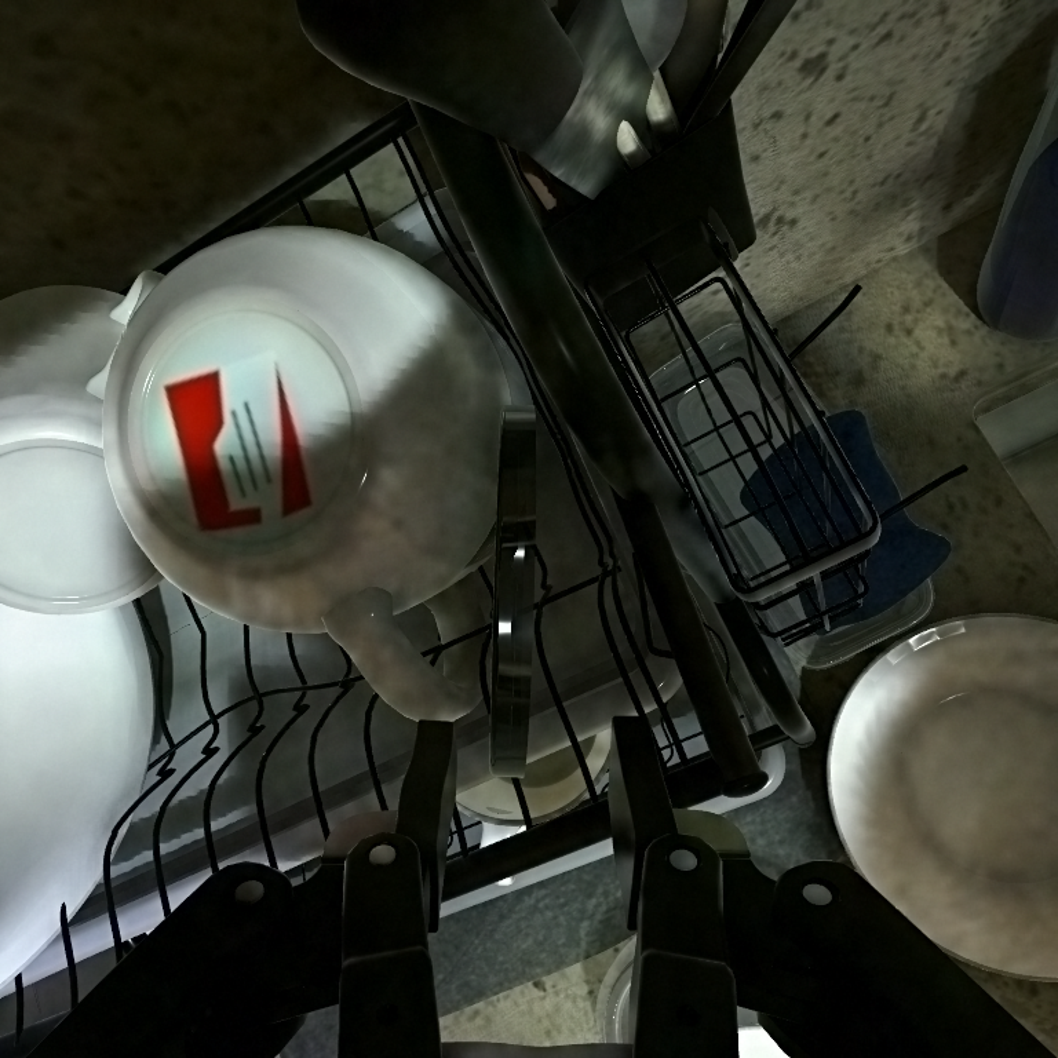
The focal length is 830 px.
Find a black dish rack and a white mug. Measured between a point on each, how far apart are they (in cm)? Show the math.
Black dish rack: at (576, 349), depth ~ 18.0 cm
White mug: at (338, 507), depth ~ 20.1 cm
Offset across the image ~ 6.6 cm
Depth offset = 20.1 - 18.0 = 2.1 cm
Total distance = sqrt(offset across the image**2 + depth offset**2) = sqrt(6.6**2 + 2.1**2) = 6.9 cm
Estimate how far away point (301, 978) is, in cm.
12.4
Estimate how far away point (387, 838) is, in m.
0.132
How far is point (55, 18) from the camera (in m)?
0.248
